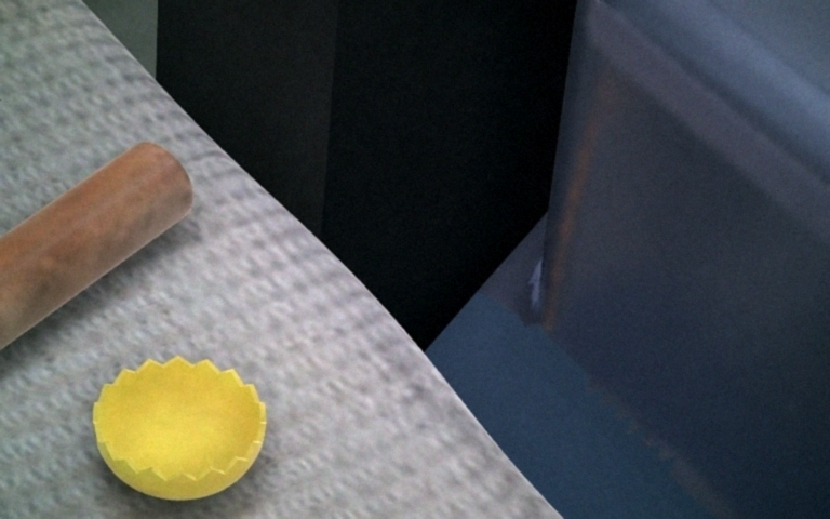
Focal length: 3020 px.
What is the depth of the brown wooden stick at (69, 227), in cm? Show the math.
Real size: about 2.6 cm
Edge pixels: (51, 202), (103, 274)
Size in the image = sqrt((103 - 51)^2 + (274 - 202)^2) = 89 px
Depth = focal length * real size / size in the image = 3020 * 2.6 / 89 = 88.2 cm
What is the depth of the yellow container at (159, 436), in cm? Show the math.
Real size: about 4.7 cm
Edge pixels: (92, 427), (265, 427)
Size in the image = 265 - 92 = 173 px
Depth = focal length * real size / size in the image = 3020 * 4.7 / 173 = 82.0 cm
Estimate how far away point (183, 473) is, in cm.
80.2
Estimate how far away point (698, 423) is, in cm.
102.4
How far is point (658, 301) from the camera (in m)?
1.020
